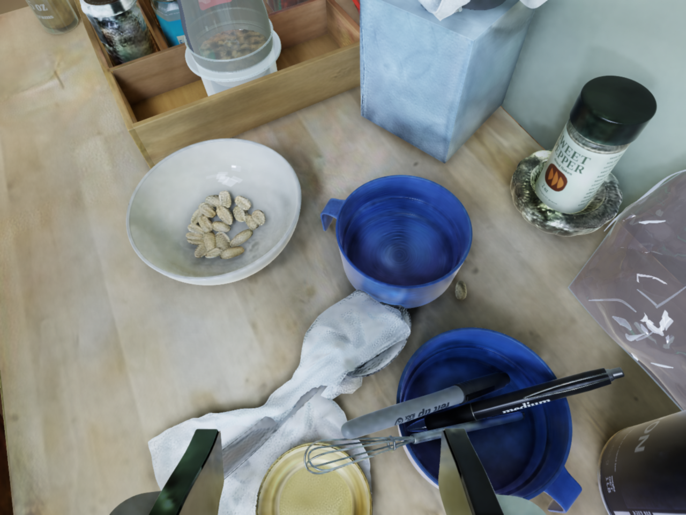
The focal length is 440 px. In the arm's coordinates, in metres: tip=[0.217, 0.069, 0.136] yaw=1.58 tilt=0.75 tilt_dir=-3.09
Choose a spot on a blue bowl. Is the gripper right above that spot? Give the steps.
Blue bowl: at (386, 244)
Going straight down, the gripper lands at: (347, 476)
Gap right in the picture ≈ 0.036 m
Gap up in the picture ≈ 0.184 m
Picture right, in the arm's axes = (cos(yaw), sin(yaw)) = (cos(1.58), sin(1.58)) = (-0.009, 1.000)
Picture up, in the arm's axes = (-sin(yaw), cos(yaw)) = (-1.000, -0.009)
Move = gap right * picture right + gap up * picture up = 0.036 * (-0.009, 1.000) + 0.184 * (-1.000, -0.009) = (-0.184, 0.034) m
Target = tip + move = (0.217, 0.069) + (-0.184, 0.034) = (0.033, 0.103) m
Distance to move = sqrt((-0.184)^2 + 0.034^2) = 0.187 m
Lined up (within 0.02 m)? 0.187 >= 0.02, so no
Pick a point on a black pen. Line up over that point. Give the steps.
Black pen: at (517, 397)
Going straight down, the gripper lands at: (347, 476)
Gap right in the picture ≈ 0.109 m
Gap up in the picture ≈ 0.042 m
Picture right, in the arm's axes = (cos(yaw), sin(yaw)) = (cos(1.58), sin(1.58)) = (-0.009, 1.000)
Picture up, in the arm's axes = (-sin(yaw), cos(yaw)) = (-1.000, -0.009)
Move = gap right * picture right + gap up * picture up = 0.109 * (-0.009, 1.000) + 0.042 * (-1.000, -0.009) = (-0.043, 0.109) m
Target = tip + move = (0.217, 0.069) + (-0.043, 0.109) = (0.174, 0.178) m
Distance to move = sqrt((-0.043)^2 + 0.109^2) = 0.117 m
Lined up already (within 0.02 m)? 0.117 >= 0.02, so no
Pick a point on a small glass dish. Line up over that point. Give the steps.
Small glass dish: at (535, 208)
Going straight down, the gripper lands at: (347, 476)
Gap right in the picture ≈ 0.162 m
Gap up in the picture ≈ 0.203 m
Picture right, in the arm's axes = (cos(yaw), sin(yaw)) = (cos(1.58), sin(1.58)) = (-0.009, 1.000)
Picture up, in the arm's axes = (-sin(yaw), cos(yaw)) = (-1.000, -0.009)
Move = gap right * picture right + gap up * picture up = 0.162 * (-0.009, 1.000) + 0.203 * (-1.000, -0.009) = (-0.204, 0.160) m
Target = tip + move = (0.217, 0.069) + (-0.204, 0.160) = (0.013, 0.229) m
Distance to move = sqrt((-0.204)^2 + 0.160^2) = 0.259 m
Lined up already (within 0.02 m)? 0.259 >= 0.02, so no
